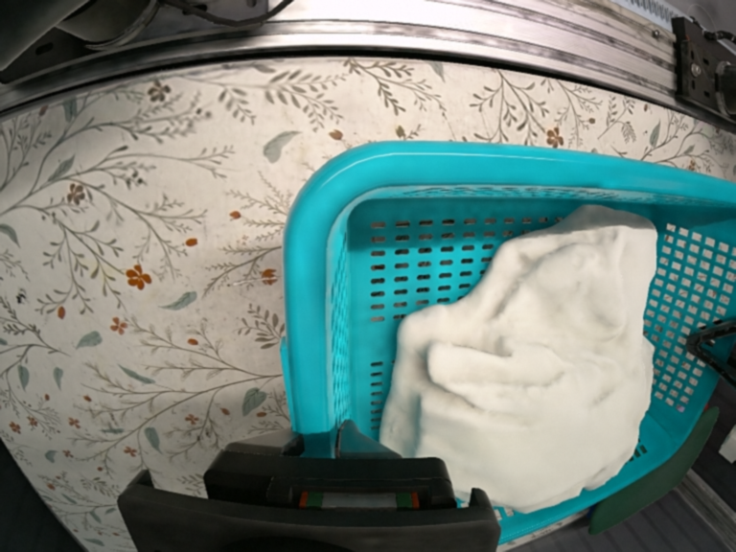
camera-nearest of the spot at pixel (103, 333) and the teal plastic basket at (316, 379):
the teal plastic basket at (316, 379)
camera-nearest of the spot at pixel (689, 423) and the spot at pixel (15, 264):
the spot at pixel (15, 264)
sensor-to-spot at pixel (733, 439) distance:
8 inches
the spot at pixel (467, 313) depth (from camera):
9 inches
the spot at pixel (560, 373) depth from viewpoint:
8 inches
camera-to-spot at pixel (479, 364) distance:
8 inches
